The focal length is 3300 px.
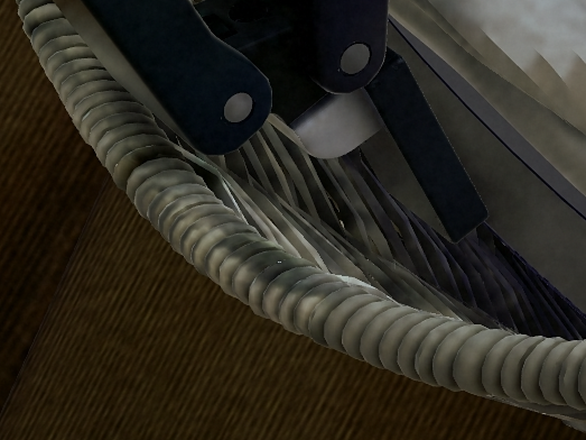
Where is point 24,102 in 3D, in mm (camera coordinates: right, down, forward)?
(-78, -34, 956)

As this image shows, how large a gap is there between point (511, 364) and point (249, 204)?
0.261 feet

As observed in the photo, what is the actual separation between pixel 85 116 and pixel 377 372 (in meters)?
0.336

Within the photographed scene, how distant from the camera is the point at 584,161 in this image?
19.02 inches

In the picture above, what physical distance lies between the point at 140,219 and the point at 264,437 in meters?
0.109

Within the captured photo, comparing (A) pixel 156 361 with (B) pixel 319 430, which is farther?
(A) pixel 156 361

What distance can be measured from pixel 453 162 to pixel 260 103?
0.132ft

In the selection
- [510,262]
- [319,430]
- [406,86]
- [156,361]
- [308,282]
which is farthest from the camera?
[156,361]

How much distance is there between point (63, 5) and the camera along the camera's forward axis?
0.463m

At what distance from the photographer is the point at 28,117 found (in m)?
0.952

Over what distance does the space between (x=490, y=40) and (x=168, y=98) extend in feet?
0.182

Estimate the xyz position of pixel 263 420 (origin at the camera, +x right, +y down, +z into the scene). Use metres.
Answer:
(-0.007, 0.050, 0.823)

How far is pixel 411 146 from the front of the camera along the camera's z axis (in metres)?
0.485

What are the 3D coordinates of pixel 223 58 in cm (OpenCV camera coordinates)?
(-1.0, -2.2, 45.7)

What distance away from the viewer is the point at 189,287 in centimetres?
87.5

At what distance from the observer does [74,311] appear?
2.965 ft

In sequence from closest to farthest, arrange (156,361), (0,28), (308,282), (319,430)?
(308,282) < (319,430) < (156,361) < (0,28)

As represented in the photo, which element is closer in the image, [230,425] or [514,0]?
[514,0]

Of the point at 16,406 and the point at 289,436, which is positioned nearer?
the point at 289,436

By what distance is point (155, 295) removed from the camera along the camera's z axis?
882 mm

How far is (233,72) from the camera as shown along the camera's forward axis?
0.459 metres

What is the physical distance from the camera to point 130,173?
472 millimetres

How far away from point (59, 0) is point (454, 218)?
7.3cm
